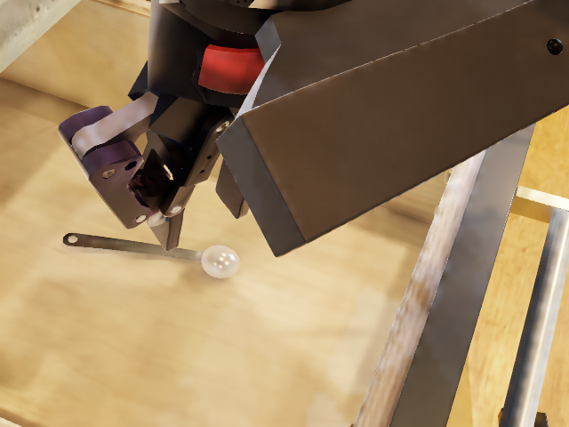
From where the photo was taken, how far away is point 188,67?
276 mm

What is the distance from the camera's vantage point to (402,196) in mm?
478

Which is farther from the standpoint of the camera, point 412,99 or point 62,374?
point 62,374

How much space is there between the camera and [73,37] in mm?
495

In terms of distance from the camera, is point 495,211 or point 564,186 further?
point 564,186

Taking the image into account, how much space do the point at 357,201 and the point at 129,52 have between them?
1.015 feet

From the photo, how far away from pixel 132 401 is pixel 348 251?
0.492 feet

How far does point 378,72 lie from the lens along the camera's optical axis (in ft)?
0.741

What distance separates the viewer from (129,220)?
33.6cm

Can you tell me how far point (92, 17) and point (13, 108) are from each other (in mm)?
93

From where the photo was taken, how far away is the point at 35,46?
0.514 metres

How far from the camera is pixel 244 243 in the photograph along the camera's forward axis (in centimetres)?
46.3

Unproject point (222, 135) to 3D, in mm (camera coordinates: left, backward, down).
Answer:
(17, -217, -21)

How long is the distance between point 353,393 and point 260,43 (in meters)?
0.216

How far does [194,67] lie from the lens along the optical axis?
0.900 ft

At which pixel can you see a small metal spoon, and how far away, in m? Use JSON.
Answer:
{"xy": [216, 257], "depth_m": 0.443}

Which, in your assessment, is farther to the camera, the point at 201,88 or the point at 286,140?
the point at 201,88

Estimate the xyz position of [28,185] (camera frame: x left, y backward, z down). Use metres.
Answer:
(0.153, -0.481, -0.017)
